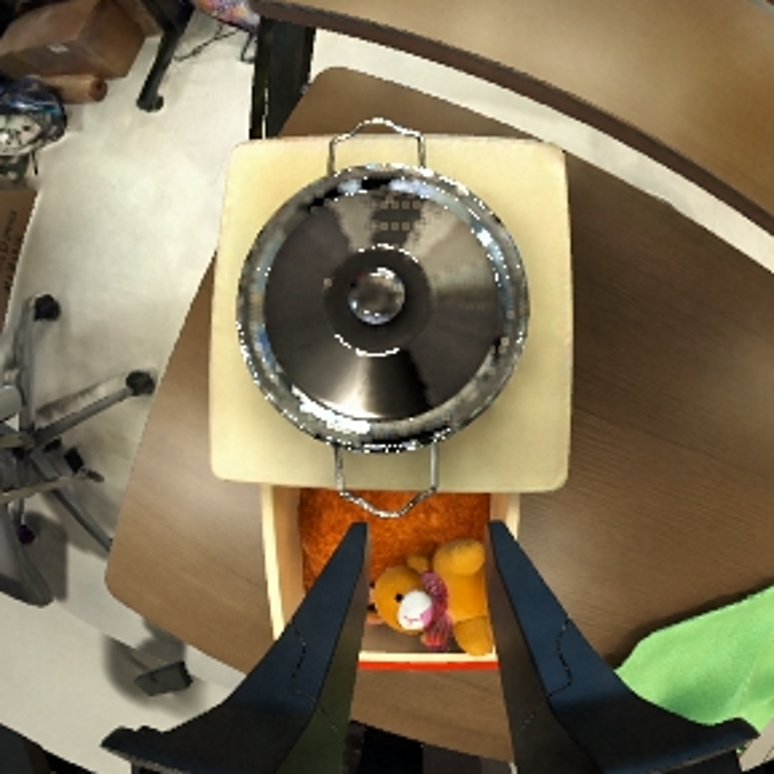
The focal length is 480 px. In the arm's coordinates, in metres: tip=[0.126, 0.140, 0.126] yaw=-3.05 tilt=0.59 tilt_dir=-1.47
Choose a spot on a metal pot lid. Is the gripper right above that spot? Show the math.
Metal pot lid: at (392, 255)
Spot straight below the gripper: (425, 493)
Offset right in the image ≈ -0.011 m
Offset up in the image ≈ 0.080 m
Image right, in the arm's axes = (cos(yaw), sin(yaw)) = (cos(-3.05), sin(-3.05)) = (-0.996, -0.091)
Image up, in the arm's axes = (-sin(yaw), cos(yaw)) = (0.091, -0.996)
Move = offset right × image right + offset up × image up = -0.011 × (-0.996, -0.091) + 0.080 × (0.091, -0.996) = (0.018, -0.079) m
New position = tip + move = (0.126, 0.140) + (0.018, -0.079) = (0.144, 0.061) m
Distance to move = √(0.018² + (-0.079)²) = 0.081 m
Lined up (within 0.02 m)? 0.081 ≥ 0.02, so no
